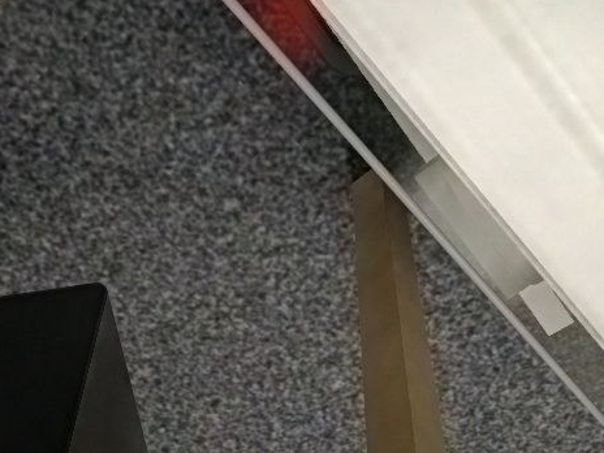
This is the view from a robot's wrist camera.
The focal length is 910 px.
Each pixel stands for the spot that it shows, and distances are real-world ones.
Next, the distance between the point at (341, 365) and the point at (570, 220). 68.2 centimeters
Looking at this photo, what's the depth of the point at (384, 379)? 50.1 centimeters
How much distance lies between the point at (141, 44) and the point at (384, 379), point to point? 34.0 centimeters
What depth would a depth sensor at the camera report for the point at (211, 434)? 87.8 centimeters
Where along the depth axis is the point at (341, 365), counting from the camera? 83.6 centimeters
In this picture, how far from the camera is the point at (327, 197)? 75.6 centimeters
